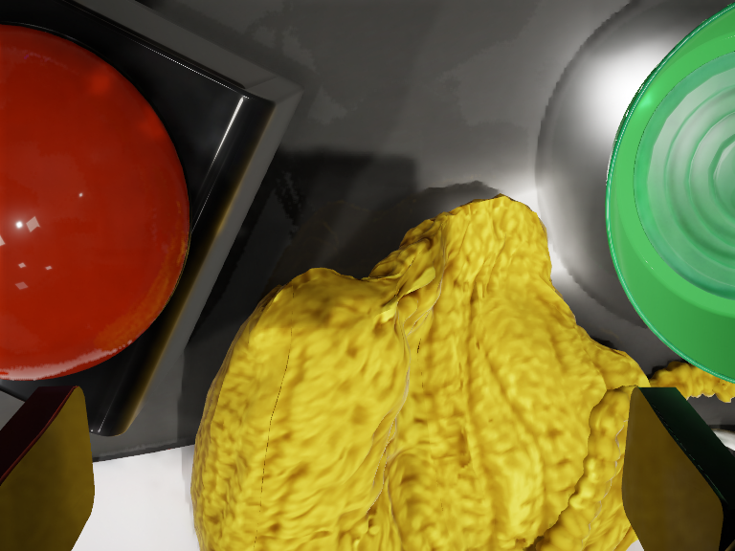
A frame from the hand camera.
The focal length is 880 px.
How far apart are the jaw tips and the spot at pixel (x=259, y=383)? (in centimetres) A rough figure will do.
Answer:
About 10 cm straight-line.
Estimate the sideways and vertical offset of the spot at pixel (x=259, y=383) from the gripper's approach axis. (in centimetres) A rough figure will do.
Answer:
Shift 3 cm left and 3 cm down.
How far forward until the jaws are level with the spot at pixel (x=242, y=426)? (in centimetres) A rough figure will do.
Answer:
Approx. 8 cm.
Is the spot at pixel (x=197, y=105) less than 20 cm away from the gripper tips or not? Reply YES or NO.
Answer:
YES
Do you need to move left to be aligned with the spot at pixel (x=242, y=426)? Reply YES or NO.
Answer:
YES
